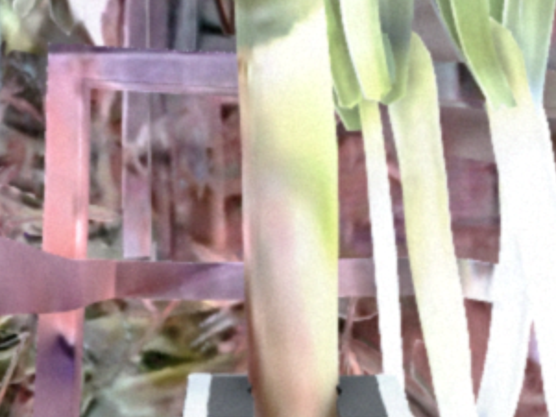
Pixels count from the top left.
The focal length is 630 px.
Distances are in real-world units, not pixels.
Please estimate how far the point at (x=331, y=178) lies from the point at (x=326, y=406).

roughly 4.8 cm

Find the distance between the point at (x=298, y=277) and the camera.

roughly 13.3 cm

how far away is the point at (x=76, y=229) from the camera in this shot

roughly 35.3 cm

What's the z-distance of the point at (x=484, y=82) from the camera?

roughly 32.9 cm

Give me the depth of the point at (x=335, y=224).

roughly 13.8 cm

